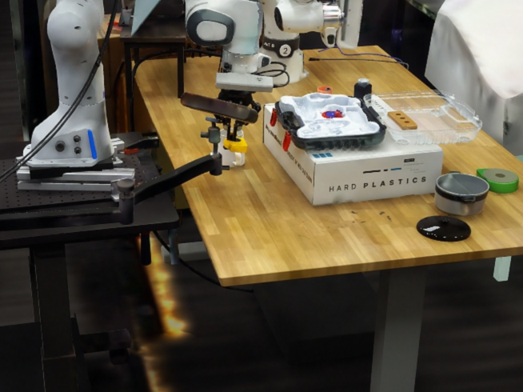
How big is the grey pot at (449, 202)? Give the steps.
Actual span ≈ 11.8 cm
Edge pixels: (435, 188), (485, 201)
Apparent span = √((485 − 435)² + (201 − 188)²) = 52 px
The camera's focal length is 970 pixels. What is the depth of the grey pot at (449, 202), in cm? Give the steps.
Distance = focal length × actual span ÷ apparent span = 970 × 11.8 ÷ 52 = 220.1 cm
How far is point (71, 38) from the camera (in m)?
2.170
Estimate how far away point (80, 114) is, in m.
2.325
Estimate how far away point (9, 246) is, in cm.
217.6
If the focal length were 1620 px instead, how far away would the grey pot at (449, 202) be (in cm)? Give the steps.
Distance = focal length × actual span ÷ apparent span = 1620 × 11.8 ÷ 52 = 367.6 cm
